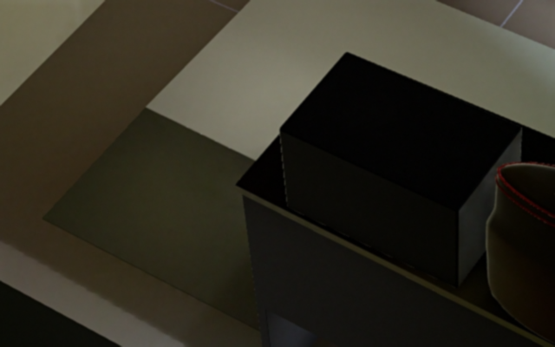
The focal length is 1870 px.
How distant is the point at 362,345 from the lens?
478.6 centimetres

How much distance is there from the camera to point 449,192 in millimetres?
4149

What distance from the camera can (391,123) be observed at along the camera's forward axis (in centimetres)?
429.3

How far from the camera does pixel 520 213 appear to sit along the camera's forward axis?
3972mm

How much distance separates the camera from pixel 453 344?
451.8 cm

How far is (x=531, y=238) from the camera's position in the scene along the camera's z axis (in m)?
4.003

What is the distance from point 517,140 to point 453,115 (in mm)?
156

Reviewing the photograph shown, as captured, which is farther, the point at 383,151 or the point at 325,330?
the point at 325,330

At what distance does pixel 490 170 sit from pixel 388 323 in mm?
616

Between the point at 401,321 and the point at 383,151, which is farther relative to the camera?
the point at 401,321

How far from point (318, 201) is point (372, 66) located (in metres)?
0.344

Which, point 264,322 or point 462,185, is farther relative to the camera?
point 264,322

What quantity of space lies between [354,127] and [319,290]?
58.8cm

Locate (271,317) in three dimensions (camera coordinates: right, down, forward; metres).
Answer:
(-0.015, 0.385, 5.014)

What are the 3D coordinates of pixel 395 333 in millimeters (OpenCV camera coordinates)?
(294, 398, 4644)

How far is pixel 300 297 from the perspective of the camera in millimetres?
4803

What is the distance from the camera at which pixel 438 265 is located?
4310 millimetres
